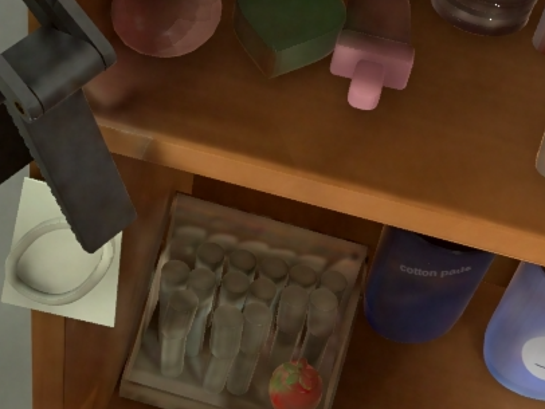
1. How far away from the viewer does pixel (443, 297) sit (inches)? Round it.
32 inches.
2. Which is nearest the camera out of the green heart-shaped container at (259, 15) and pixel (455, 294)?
The green heart-shaped container at (259, 15).
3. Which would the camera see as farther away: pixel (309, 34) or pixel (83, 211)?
Pixel (309, 34).
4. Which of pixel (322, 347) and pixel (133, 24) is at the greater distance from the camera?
Pixel (322, 347).
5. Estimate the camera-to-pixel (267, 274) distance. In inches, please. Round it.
31 inches.
